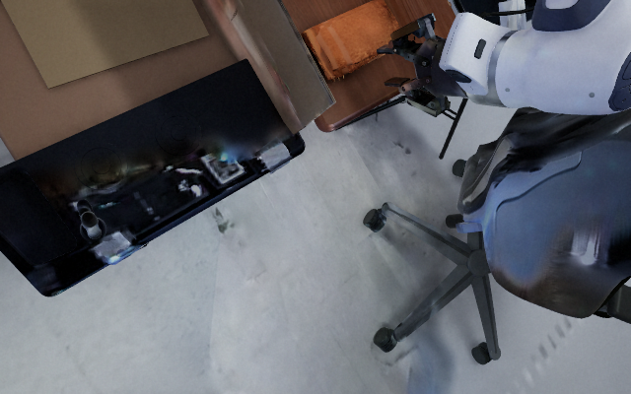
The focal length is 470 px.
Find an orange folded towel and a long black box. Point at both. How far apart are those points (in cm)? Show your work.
Orange folded towel: at (348, 47), depth ≈ 72.1 cm
Long black box: at (140, 190), depth ≈ 66.0 cm
Gap across the image ≈ 37.2 cm
Depth gap = 72.1 - 66.0 = 6.1 cm
Distance = √(gap across the image² + depth gap²) = √(37.2² + 6.1²) = 37.7 cm
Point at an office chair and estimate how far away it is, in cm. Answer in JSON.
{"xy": [561, 188], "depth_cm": 95.6}
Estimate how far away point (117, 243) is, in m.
0.642
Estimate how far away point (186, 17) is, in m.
0.766
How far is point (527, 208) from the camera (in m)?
1.034
